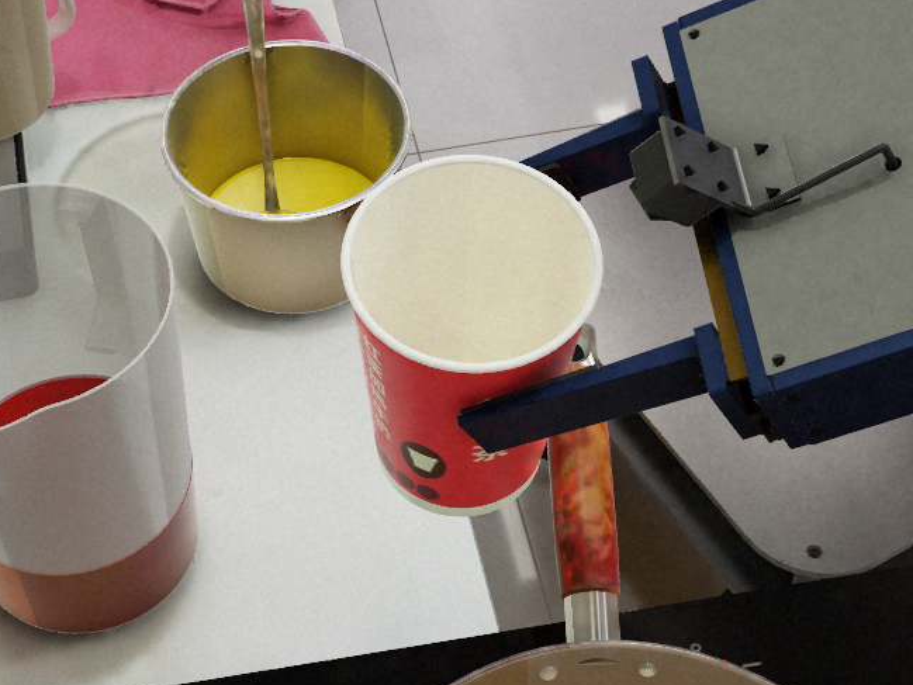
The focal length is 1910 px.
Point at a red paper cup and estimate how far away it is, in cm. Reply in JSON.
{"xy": [479, 232], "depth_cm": 70.6}
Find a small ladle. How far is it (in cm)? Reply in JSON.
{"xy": [255, 7], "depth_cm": 108.9}
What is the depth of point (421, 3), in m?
2.503
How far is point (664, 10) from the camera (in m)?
2.481
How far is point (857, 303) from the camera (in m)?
0.593
